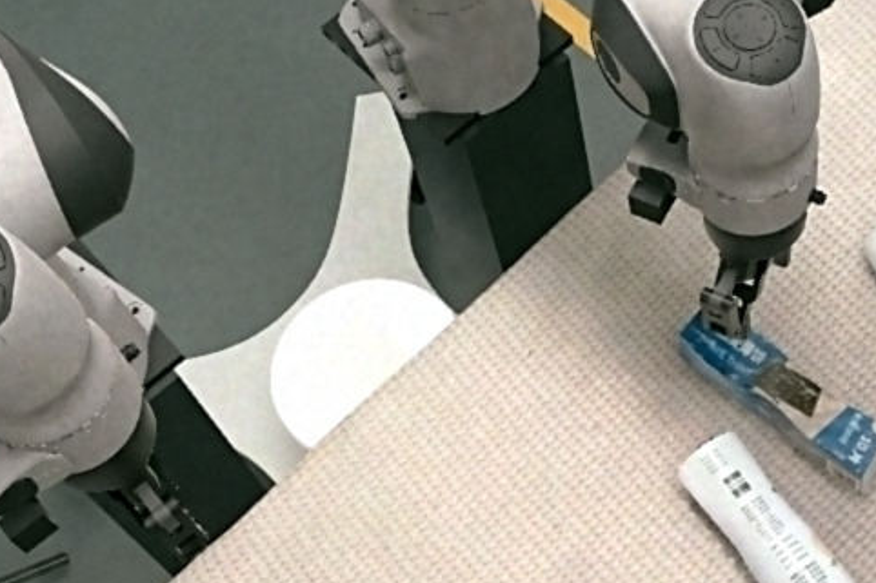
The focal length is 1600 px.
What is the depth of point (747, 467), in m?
1.331
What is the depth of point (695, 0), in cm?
100.0
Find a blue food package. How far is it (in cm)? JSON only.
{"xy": [778, 380], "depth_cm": 136.3}
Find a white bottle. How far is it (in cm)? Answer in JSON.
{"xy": [780, 551], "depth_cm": 129.1}
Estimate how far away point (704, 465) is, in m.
1.335
